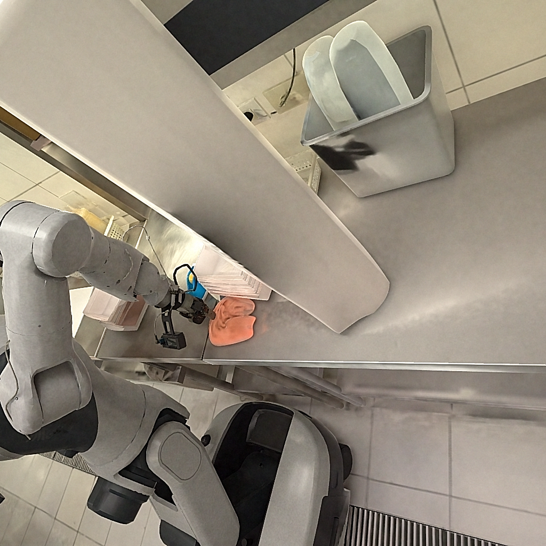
<question>What distance is the gray bin at x=402, y=137 from the camera at?</question>
<answer>75.1 cm</answer>
<question>How far does pixel x=48, y=73 lie from the point of view of this shot?</question>
<answer>35.4 cm</answer>
<question>I'm wondering how far pixel x=415, y=511 is from the gray bin at x=402, y=137.</question>
<answer>127.3 cm</answer>
<question>Along the optical axis, what's the offset from pixel x=85, y=110 to pixel x=321, y=403?</question>
<answer>137.2 cm</answer>
